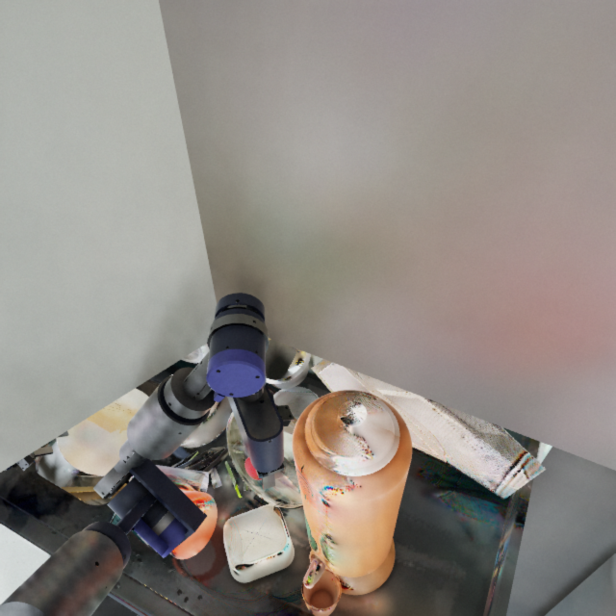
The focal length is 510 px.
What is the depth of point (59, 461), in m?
1.38
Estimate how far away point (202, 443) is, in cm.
130.4
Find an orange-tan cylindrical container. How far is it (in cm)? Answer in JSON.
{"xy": [355, 524], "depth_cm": 80.2}
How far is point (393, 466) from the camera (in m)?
0.75
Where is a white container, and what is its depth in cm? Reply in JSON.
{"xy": [254, 555], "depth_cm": 105.2}
